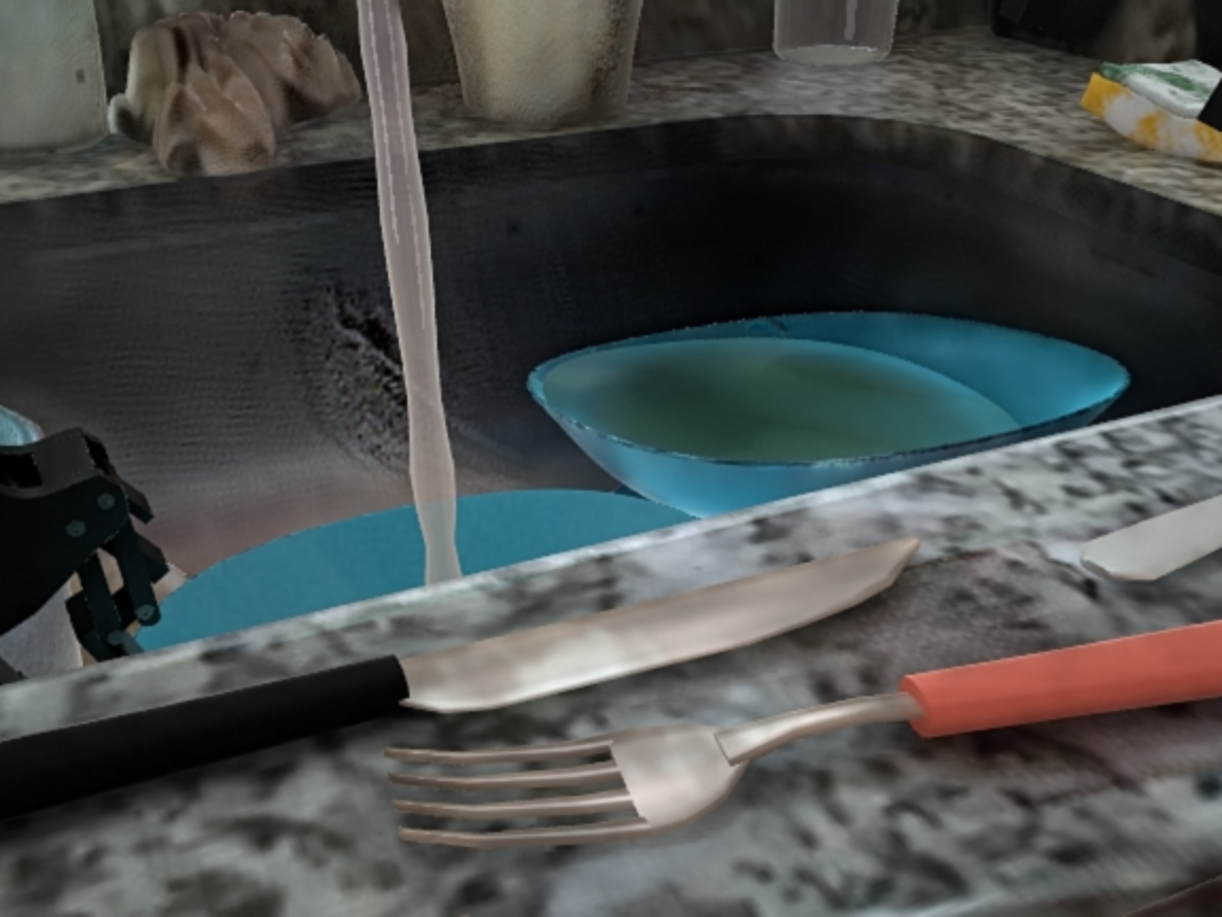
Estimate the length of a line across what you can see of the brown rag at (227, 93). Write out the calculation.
Actual size ~ 11.0 cm
Edge pixels: (117, 93), (360, 93)
Apparent size = 360 - 117 = 243 px
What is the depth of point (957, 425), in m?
0.542
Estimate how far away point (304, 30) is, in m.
0.605
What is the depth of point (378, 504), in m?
0.585
